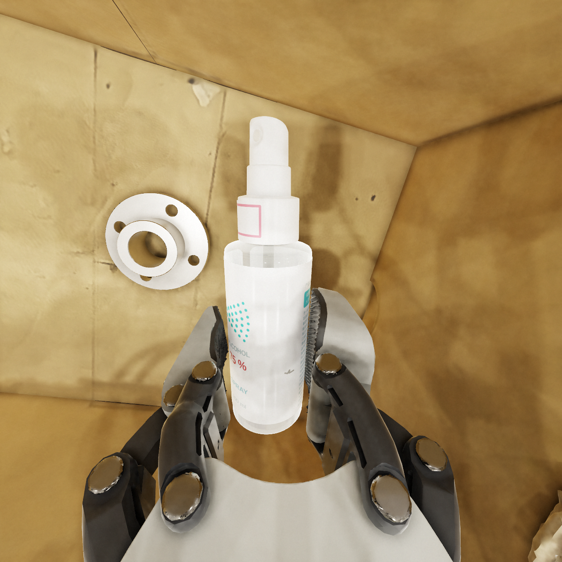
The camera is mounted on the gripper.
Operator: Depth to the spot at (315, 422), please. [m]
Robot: 0.09 m
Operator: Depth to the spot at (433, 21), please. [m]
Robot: 0.06 m
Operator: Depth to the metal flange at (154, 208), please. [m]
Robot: 0.14 m
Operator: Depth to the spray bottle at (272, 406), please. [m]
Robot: 0.12 m
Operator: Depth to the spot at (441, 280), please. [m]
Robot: 0.11 m
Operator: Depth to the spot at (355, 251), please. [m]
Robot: 0.16 m
